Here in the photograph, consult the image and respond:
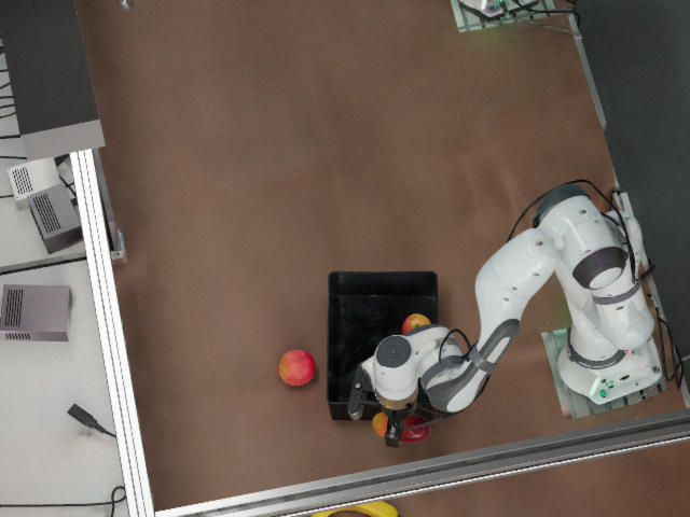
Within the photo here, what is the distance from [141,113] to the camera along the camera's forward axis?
5037 mm

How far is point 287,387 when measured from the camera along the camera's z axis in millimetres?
4685

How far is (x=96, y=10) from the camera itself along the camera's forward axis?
5.183 m

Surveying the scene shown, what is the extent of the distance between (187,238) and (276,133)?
34.8 cm

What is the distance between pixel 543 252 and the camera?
402.1 centimetres

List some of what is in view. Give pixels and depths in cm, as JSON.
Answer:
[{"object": "red pomegranate", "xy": [303, 366], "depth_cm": 463.3}]

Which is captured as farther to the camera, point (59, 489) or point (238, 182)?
point (238, 182)

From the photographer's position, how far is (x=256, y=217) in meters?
4.895

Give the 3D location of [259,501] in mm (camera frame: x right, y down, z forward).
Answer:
(-134, 380, 3314)

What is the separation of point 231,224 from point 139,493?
162.4cm

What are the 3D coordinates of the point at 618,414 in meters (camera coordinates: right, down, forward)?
(0.598, 0.341, 4.639)

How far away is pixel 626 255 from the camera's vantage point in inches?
160.59

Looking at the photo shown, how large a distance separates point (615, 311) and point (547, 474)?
473 millimetres

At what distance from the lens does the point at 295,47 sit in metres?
5.120

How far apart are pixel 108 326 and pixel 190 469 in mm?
1178

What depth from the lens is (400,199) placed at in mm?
4910

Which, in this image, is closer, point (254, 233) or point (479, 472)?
point (479, 472)

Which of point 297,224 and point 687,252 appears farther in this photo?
point 687,252
